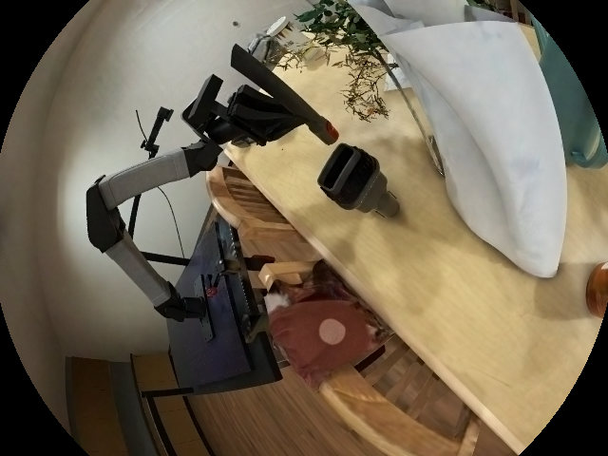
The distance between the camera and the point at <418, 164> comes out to 314 mm.
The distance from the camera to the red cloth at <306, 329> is 255 mm.
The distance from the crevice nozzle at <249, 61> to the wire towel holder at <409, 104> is 193 mm.
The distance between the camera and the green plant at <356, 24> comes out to 210 mm.
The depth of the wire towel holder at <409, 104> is 166 mm.
